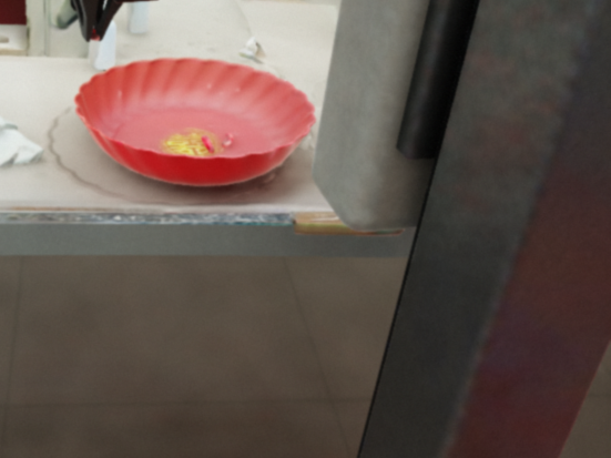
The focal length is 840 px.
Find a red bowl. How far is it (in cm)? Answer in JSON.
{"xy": [183, 101], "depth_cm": 97.9}
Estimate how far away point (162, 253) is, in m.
0.793
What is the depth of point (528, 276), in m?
0.502
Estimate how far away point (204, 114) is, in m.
0.964
